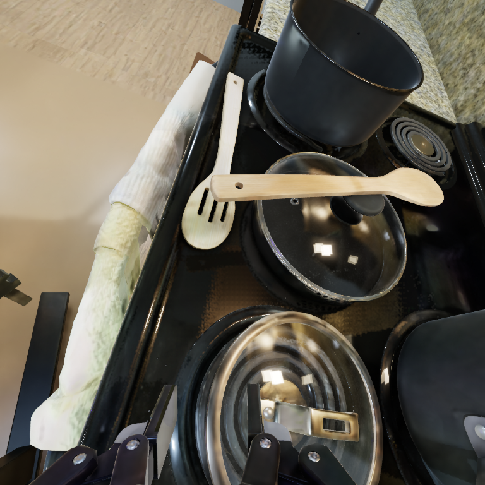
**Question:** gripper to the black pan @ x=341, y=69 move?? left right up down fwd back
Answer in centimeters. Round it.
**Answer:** 13 centimeters right, 28 centimeters up, 18 centimeters forward.

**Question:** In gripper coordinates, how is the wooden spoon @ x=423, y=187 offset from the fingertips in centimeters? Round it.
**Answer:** 23 centimeters right, 14 centimeters up, 17 centimeters forward.

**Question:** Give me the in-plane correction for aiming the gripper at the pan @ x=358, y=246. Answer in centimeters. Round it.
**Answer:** 14 centimeters right, 7 centimeters up.

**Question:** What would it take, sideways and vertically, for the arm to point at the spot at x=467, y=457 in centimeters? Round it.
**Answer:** 19 centimeters right, 8 centimeters down.

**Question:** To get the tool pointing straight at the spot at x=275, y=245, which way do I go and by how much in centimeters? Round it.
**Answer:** 5 centimeters right, 7 centimeters up.

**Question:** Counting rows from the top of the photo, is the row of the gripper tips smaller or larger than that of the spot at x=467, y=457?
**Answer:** Smaller.

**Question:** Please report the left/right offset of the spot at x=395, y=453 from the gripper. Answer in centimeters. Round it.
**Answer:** 17 centimeters right.

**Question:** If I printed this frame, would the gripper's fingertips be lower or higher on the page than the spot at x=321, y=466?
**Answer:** Higher.

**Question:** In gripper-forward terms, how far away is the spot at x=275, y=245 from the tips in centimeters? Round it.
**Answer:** 13 centimeters.

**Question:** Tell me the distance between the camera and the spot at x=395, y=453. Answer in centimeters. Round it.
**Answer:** 26 centimeters.

